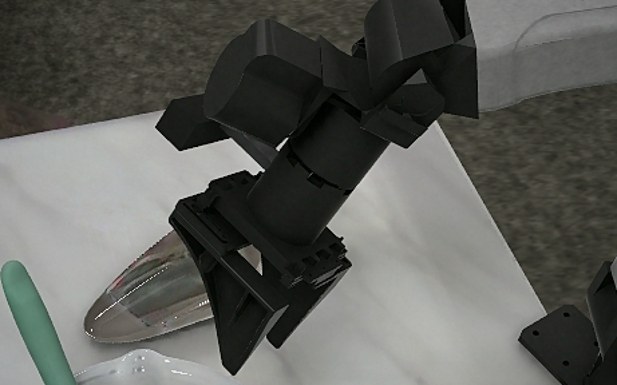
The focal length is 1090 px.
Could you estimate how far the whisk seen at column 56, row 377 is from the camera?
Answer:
about 2.6 ft
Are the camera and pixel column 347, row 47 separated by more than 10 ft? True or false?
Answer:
false
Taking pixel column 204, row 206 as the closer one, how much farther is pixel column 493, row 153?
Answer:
about 4.9 ft
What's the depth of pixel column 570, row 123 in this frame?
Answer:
about 7.6 ft
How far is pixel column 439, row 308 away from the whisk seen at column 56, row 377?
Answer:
about 1.3 ft
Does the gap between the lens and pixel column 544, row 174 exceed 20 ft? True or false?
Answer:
false
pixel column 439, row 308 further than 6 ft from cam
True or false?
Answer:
false
